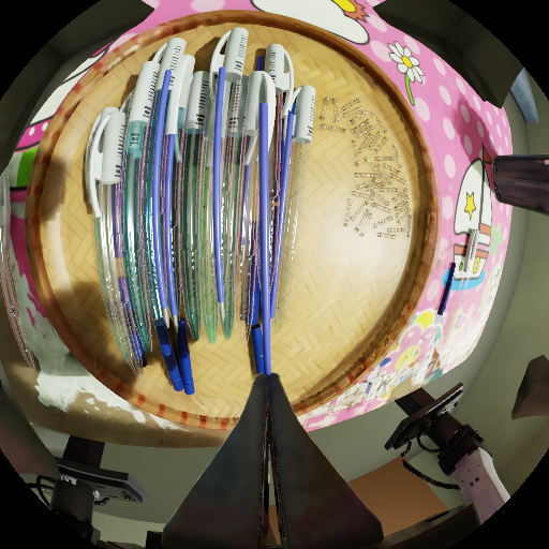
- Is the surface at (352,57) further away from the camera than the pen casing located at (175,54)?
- Yes.
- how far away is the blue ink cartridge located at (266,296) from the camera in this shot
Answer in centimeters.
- 7.7 cm.
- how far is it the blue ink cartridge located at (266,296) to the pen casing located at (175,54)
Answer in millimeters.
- 118 mm.
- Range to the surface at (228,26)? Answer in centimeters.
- 6.5 cm.
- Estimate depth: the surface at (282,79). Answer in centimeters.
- 8.4 cm.
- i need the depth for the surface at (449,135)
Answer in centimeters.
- 13.6 cm.
